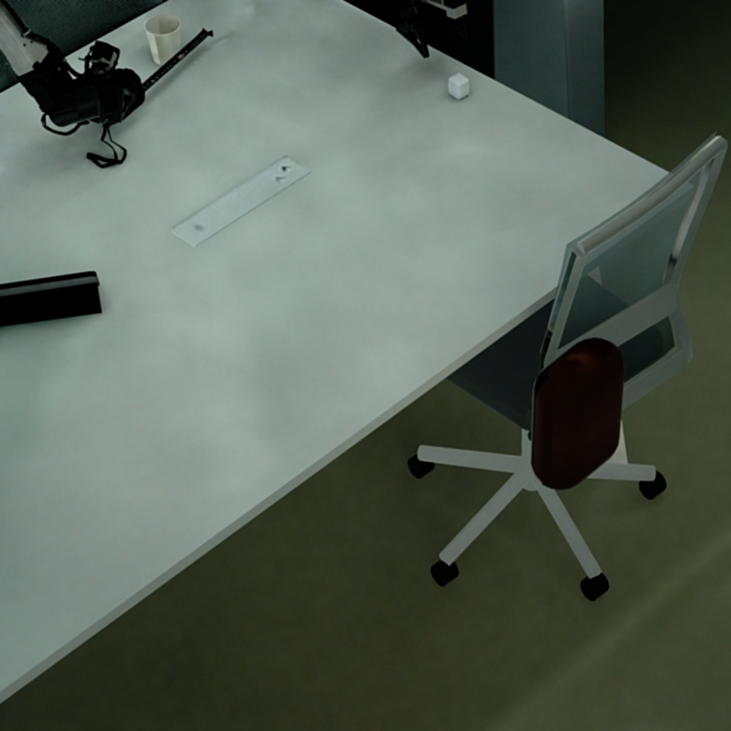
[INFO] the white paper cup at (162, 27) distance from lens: 4.15 meters
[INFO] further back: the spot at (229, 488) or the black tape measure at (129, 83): the black tape measure at (129, 83)
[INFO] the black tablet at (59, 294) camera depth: 3.60 meters
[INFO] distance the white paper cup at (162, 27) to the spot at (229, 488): 1.23 meters
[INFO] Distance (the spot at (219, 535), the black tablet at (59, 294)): 0.61 meters
